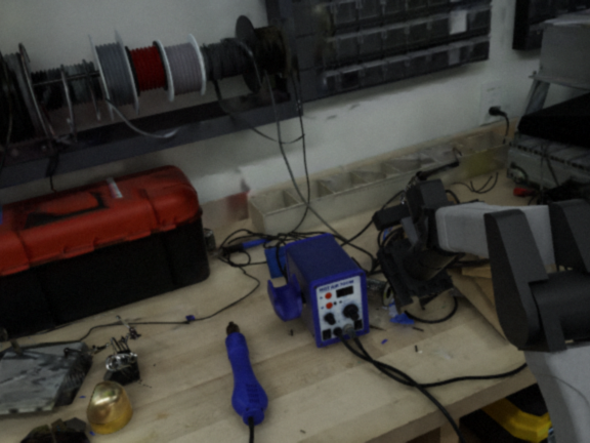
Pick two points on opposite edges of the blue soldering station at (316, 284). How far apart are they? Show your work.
Real size ≈ 20.5 cm
Endpoints: (313, 235), (320, 347)
Size in pixels = √((320 - 313)² + (347 - 235)²) = 112 px
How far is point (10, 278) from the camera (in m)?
1.02
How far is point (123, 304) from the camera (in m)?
1.13
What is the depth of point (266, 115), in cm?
117.8
